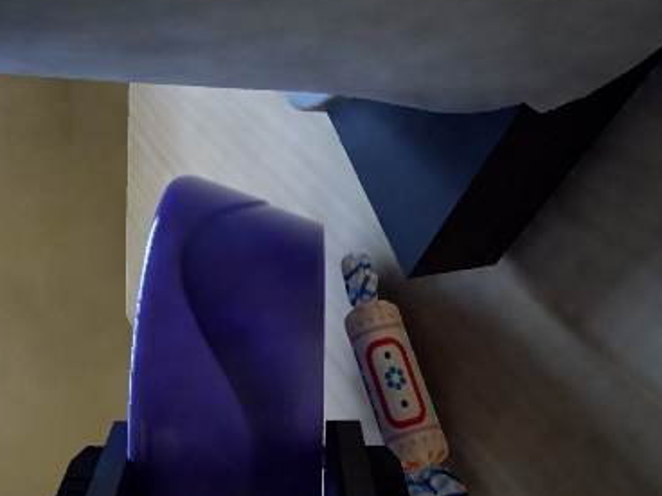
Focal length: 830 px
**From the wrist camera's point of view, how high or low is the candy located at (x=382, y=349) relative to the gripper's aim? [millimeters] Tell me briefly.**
Moving 8 mm up aligns it.

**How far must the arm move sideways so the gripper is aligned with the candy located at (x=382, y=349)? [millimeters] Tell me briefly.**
Around 34 mm right.

